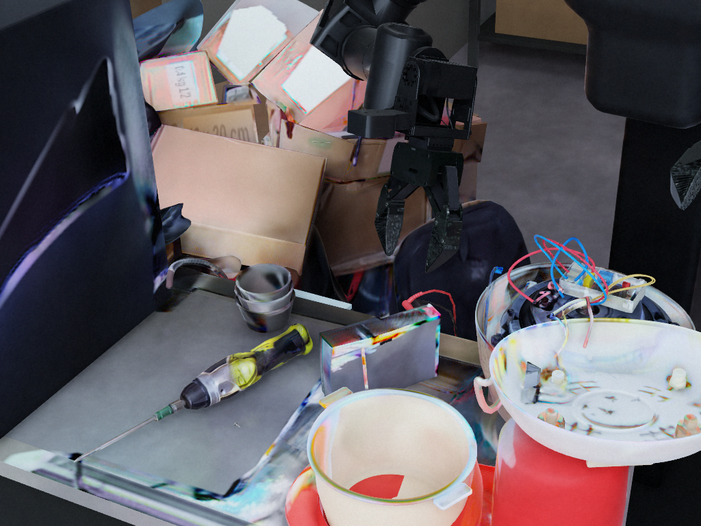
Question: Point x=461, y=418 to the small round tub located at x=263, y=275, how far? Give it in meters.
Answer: ~0.49 m

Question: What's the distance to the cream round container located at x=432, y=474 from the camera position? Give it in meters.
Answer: It's 1.30 m away.

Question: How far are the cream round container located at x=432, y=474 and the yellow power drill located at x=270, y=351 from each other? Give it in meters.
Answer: Roughly 0.31 m.

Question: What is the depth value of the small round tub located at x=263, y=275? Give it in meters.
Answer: About 1.60 m from the camera.

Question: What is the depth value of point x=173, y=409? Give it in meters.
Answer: Roughly 1.39 m.

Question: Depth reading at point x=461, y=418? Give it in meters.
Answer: Close to 1.22 m.

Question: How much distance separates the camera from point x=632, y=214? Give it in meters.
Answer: Maybe 1.74 m.

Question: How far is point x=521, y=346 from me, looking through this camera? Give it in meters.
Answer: Point x=521, y=346 sits about 1.21 m away.

